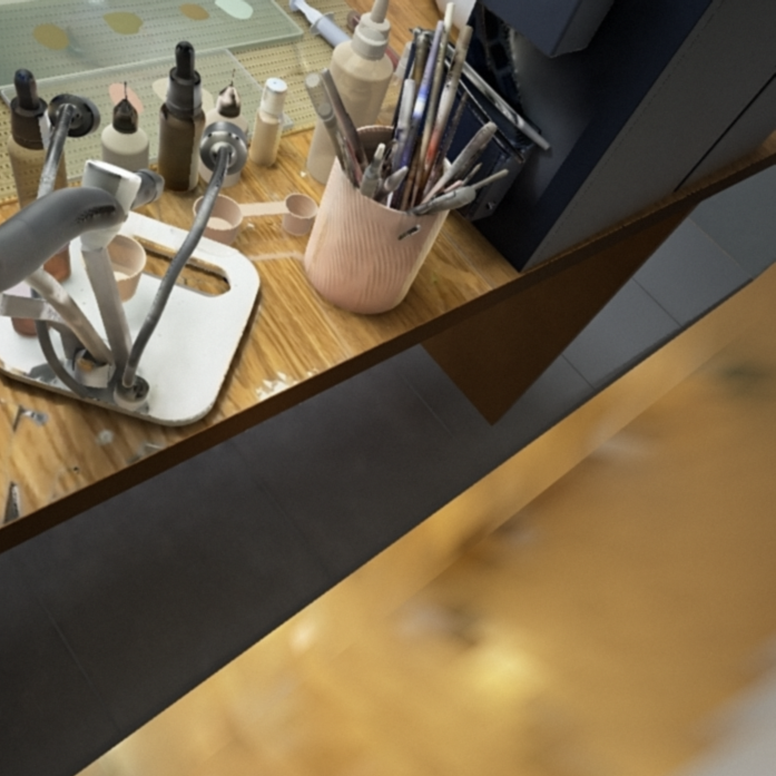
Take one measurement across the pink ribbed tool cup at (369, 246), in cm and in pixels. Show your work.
Physical span ≈ 7.7 cm
Edges: (315, 220), (418, 270)
Span in the image = √((418 - 315)² + (270 - 220)²) = 114 px
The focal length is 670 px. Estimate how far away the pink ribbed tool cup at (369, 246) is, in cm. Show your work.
Distance from the camera = focal length × physical span / span in the image = 670 × 7.7 / 114 = 45.3 cm
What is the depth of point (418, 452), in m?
1.346
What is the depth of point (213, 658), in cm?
105.3
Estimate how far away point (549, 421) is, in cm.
148.0
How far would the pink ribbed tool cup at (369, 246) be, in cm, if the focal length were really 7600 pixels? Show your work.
Distance from the camera = focal length × physical span / span in the image = 7600 × 7.7 / 114 = 513.3 cm
